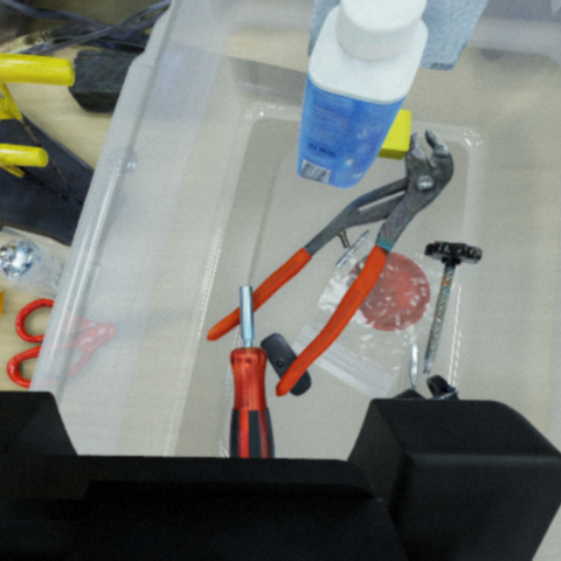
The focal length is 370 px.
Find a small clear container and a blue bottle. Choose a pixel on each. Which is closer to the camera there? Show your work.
Small clear container: at (16, 260), depth ≈ 24.6 cm
Blue bottle: at (375, 90), depth ≈ 19.9 cm
Compare the depths: 19.9 < 24.6
Closer: blue bottle
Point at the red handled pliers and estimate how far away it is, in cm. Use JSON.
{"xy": [441, 164], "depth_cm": 29.1}
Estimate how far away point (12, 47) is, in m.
0.374
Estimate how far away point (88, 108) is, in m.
0.352
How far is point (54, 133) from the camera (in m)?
0.362
